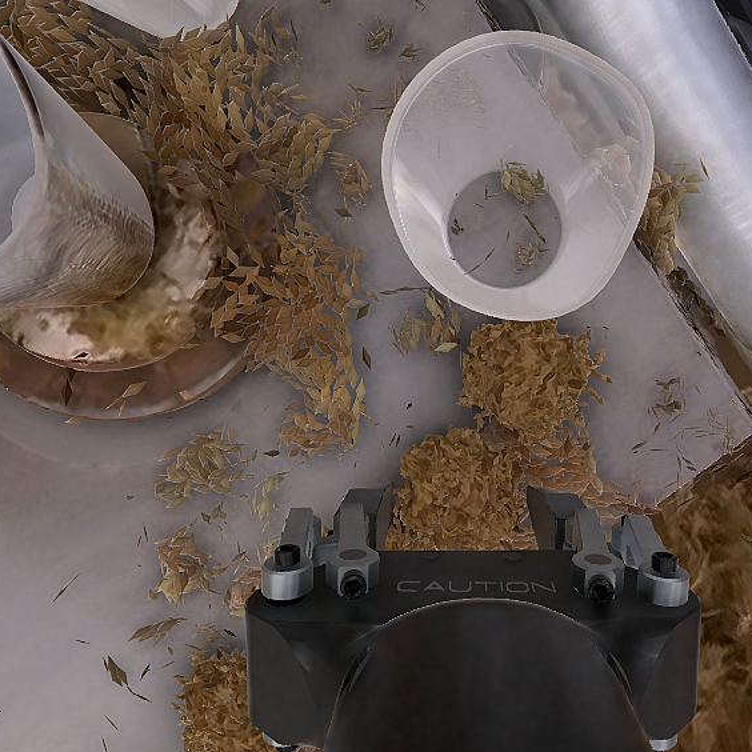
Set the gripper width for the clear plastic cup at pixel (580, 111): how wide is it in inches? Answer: About 3.0 inches.
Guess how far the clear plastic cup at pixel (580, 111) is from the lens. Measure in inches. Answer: Estimated at 7.3 inches.
